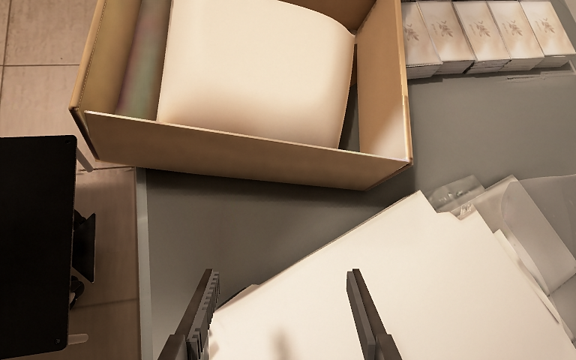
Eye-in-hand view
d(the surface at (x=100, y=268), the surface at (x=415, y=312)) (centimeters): 108.2
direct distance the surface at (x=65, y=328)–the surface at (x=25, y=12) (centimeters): 122.5
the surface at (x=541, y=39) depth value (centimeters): 48.0
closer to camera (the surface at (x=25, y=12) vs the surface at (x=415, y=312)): surface at (x=415, y=312)
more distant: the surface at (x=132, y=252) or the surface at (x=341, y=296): surface at (x=132, y=252)
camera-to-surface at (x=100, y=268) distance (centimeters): 114.7
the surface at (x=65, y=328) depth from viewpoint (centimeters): 79.8
